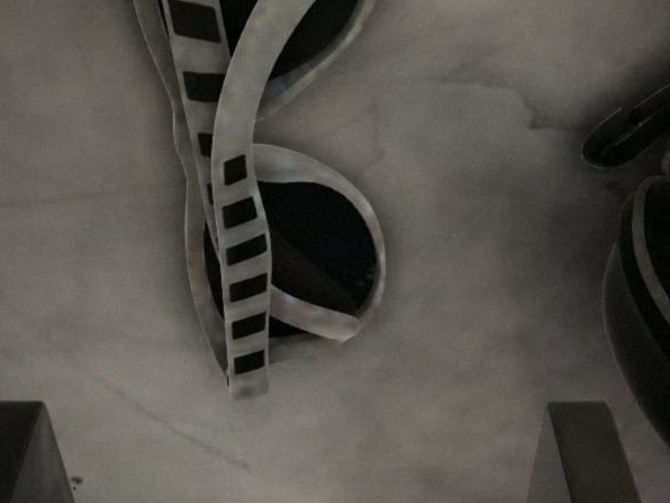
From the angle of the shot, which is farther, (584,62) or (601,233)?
(601,233)

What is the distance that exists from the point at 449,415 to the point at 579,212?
0.238 ft

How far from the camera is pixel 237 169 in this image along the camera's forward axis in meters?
0.14

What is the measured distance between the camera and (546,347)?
232 mm

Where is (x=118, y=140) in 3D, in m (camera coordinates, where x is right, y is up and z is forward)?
(-0.043, 0.022, 0.177)

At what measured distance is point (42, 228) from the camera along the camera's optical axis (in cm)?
18.8

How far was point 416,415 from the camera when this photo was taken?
24.4cm

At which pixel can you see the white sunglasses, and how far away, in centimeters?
(240, 56), 13.3 centimeters

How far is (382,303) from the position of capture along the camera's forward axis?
21.5cm

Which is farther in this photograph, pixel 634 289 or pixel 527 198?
pixel 527 198

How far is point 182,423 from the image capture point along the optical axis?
234mm

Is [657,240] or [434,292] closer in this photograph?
[657,240]

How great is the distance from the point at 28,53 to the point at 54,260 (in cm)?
5.0

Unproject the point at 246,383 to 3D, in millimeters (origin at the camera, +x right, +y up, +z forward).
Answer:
(-19, -29, 193)

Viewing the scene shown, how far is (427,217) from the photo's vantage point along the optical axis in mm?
200

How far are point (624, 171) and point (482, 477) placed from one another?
0.364 ft

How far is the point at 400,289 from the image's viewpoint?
0.21m

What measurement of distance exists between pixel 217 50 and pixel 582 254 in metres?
0.11
